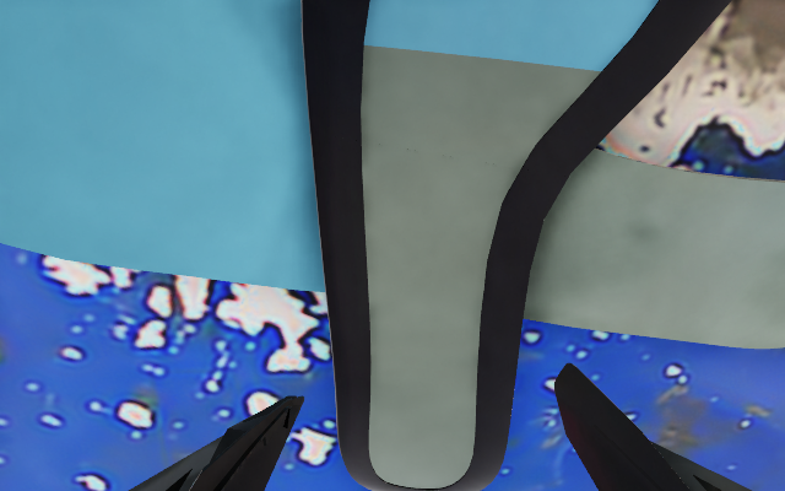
hand-frame displacement to point x=222, y=415	0.07 metres to the left, then 0.05 metres down, then 0.03 metres forward.
point x=580, y=61 side relative to gripper (left/right)	Right.
measured fingertip distance to point x=396, y=79	0.07 metres.
Image-frame vertical shift to point the jaws at point x=580, y=61	Up.
